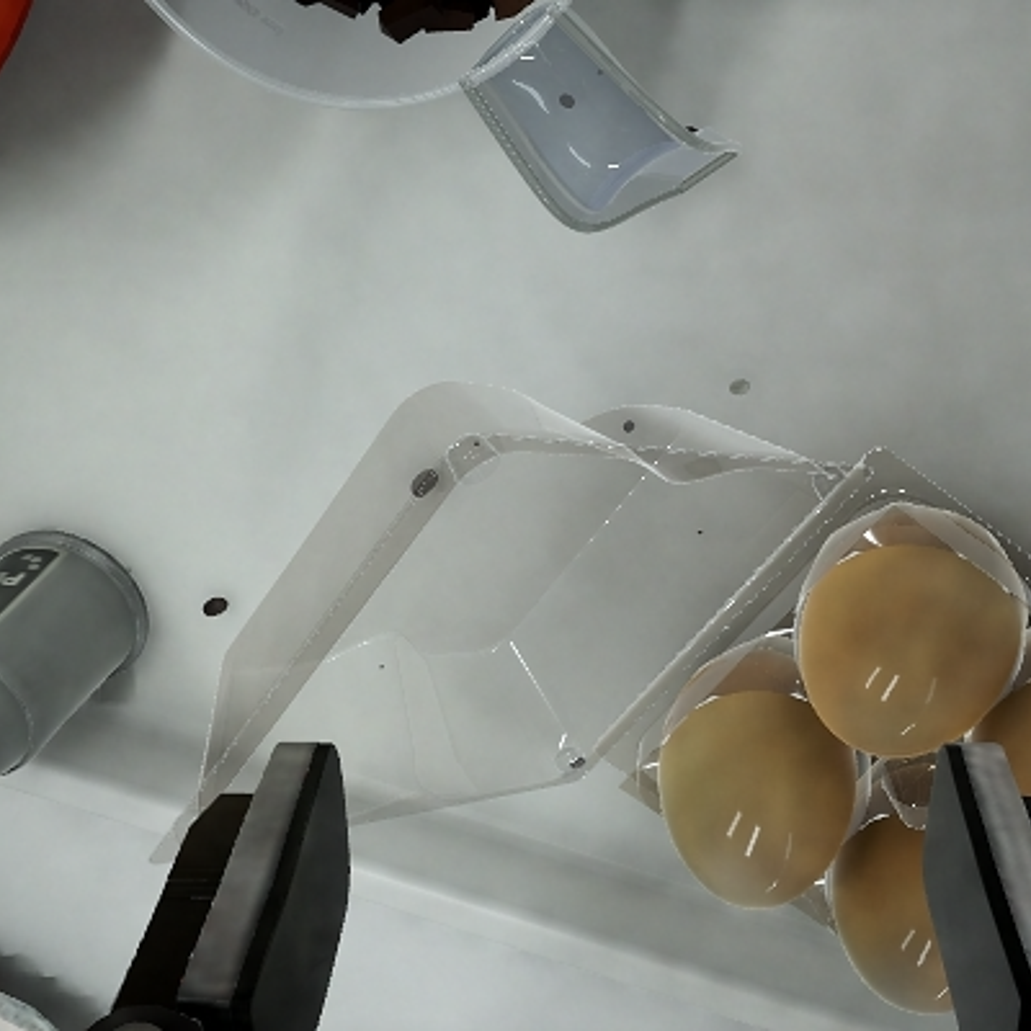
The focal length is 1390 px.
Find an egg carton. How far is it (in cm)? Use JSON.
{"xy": [506, 560], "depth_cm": 28.2}
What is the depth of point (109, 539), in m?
0.36
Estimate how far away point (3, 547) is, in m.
0.37
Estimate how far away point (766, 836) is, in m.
0.29
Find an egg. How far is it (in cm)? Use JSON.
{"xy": [931, 614], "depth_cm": 27.1}
